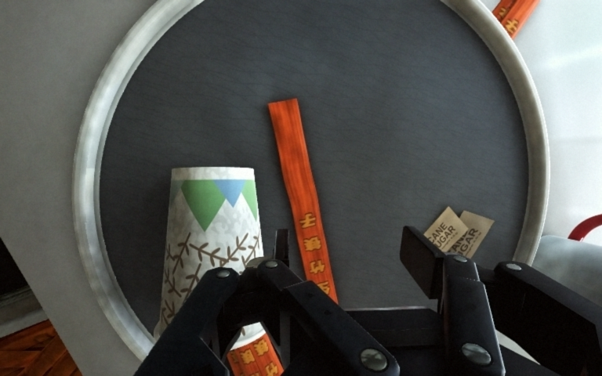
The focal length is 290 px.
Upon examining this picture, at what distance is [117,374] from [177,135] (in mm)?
243

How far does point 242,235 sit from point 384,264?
0.546ft

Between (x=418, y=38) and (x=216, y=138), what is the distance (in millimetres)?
211

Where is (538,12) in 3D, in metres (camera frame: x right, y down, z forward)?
(0.261, -0.193, 0.314)

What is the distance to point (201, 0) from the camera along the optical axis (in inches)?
9.17

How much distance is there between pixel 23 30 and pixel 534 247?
0.53 m

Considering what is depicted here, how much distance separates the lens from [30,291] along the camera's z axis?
0.39m

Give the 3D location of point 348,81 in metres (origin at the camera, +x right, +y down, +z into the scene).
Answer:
(0.044, -0.098, 0.265)

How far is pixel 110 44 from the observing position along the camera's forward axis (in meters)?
0.24

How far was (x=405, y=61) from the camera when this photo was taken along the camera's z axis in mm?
272

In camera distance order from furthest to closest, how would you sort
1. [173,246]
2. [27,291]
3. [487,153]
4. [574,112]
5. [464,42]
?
[27,291] → [574,112] → [487,153] → [464,42] → [173,246]

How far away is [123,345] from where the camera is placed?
28.0 centimetres

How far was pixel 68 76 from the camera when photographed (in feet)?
0.79

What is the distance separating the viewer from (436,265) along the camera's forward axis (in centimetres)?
12.7

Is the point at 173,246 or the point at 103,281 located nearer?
the point at 173,246

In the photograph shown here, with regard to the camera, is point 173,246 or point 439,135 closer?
point 173,246

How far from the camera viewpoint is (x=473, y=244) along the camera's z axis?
0.31m
